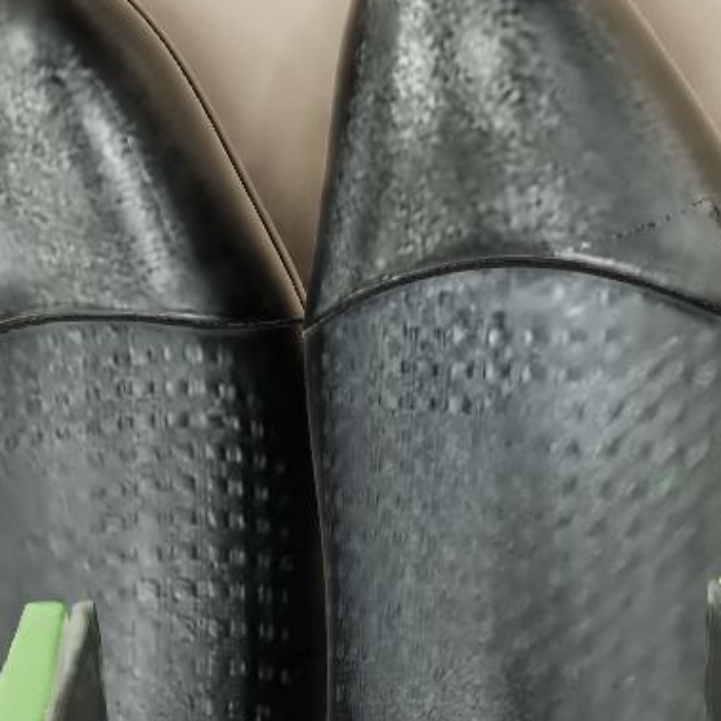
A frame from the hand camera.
Along the viewing direction, how far away is the point at (130, 607) in cm?
22.8
In this image, is the point at (417, 588) over 10 cm away from the camera?
Yes.
How far from the camera would you say the point at (370, 175) is in cm?
22.7
Could you check if the point at (604, 345) is closer to the camera than 30 cm?
Yes.
Looking at this photo, what's the depth of the point at (465, 550) in cm?
21.6
